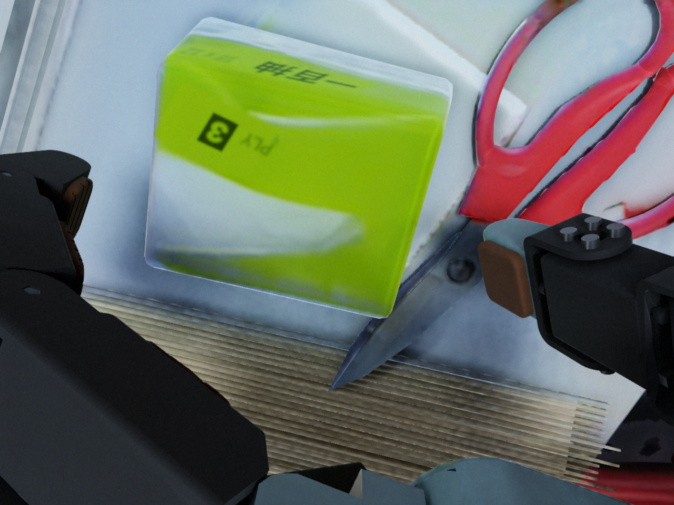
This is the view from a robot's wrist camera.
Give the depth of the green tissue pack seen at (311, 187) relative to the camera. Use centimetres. Roughly 20.7cm.
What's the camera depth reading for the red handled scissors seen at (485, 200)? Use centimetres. I'd say 24.8cm.
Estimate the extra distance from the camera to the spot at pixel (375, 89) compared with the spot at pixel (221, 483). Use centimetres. The spot at pixel (375, 89) is farther by 14.0cm.
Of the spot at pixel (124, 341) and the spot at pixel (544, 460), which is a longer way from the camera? The spot at pixel (544, 460) is the farther one.
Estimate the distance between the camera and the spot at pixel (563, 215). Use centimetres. Approximately 24.9cm.
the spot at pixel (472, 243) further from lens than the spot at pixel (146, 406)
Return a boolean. True
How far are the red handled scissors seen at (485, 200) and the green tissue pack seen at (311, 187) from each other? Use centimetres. I'd say 8.0cm.
